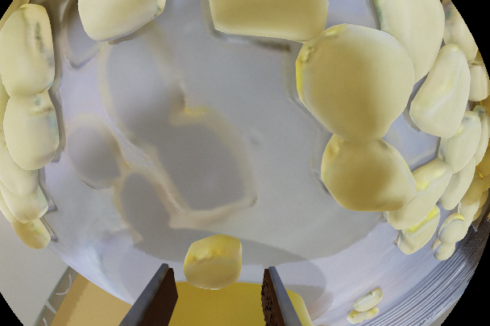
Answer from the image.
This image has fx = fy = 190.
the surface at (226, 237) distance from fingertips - 31 mm
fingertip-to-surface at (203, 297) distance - 35 mm
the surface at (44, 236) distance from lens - 105 mm
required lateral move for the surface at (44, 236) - Left
